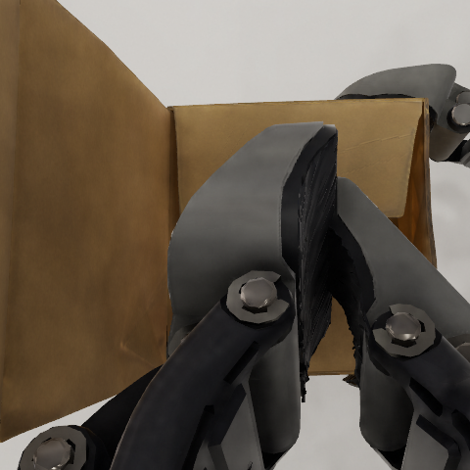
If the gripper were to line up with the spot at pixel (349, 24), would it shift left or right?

Right.

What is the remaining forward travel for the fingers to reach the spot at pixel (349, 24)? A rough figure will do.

10 inches from the fingertips.

